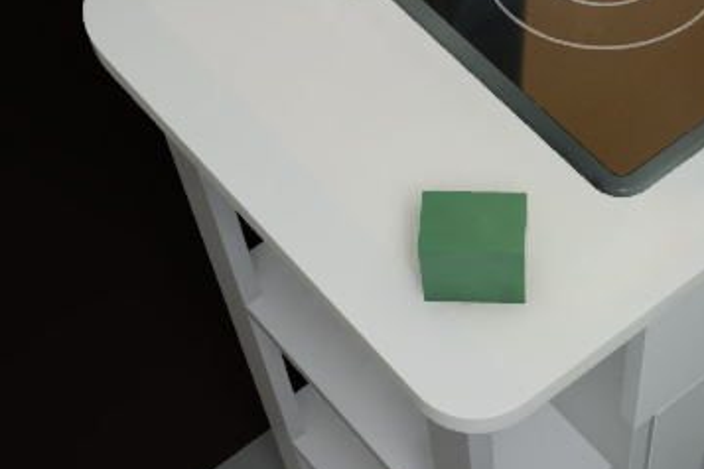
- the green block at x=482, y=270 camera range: 21.6 inches
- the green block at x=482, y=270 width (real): 1.6 inches
